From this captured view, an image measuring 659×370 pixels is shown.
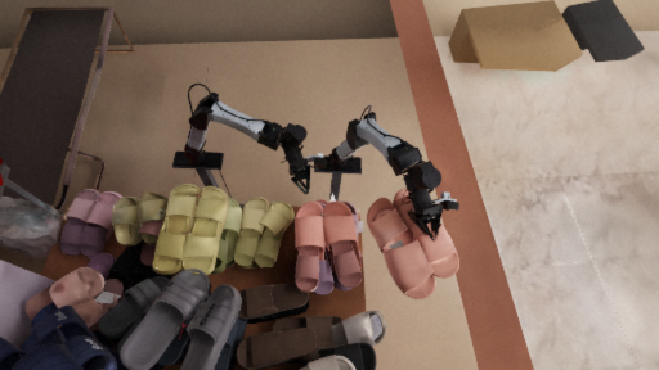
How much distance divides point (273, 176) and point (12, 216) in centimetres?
138.4

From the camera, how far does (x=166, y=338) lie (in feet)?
3.392

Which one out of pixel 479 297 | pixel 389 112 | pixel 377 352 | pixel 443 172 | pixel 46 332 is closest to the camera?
pixel 46 332

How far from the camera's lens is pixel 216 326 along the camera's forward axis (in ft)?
3.322

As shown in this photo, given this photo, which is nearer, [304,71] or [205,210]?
[205,210]

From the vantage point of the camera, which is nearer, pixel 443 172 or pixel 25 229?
pixel 25 229

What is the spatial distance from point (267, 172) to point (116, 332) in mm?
1514

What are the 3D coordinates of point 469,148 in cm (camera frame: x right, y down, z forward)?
(100.2, -26.3, 263.6)

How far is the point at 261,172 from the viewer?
2.497 metres

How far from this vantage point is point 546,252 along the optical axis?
2279mm

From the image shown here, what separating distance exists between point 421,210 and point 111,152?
234.6cm

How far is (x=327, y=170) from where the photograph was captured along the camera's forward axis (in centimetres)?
162.1

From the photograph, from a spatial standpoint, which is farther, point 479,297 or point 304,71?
point 304,71

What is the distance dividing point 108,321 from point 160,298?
235 millimetres

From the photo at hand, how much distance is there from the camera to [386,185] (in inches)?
97.41

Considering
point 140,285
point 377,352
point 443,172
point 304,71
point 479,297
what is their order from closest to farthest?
point 140,285 → point 377,352 → point 479,297 → point 443,172 → point 304,71

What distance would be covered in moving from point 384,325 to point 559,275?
1597 mm

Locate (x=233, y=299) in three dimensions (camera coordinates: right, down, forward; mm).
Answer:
(-280, 337, 1073)

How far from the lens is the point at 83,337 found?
101.8cm

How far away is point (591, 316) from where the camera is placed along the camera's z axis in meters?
2.103

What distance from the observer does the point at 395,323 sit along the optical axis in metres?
2.059

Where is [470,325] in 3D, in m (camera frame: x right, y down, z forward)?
(0.791, 0.791, 2.063)

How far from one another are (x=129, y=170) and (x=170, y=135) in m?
0.363
